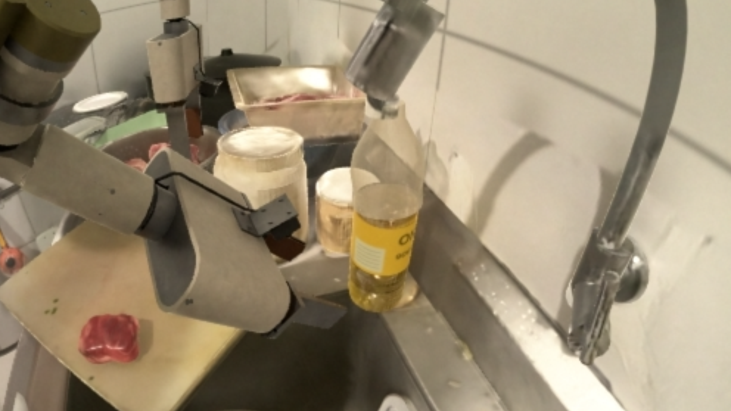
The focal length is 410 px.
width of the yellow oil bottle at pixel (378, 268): 2.6 inches
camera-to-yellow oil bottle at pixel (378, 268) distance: 16.6 inches
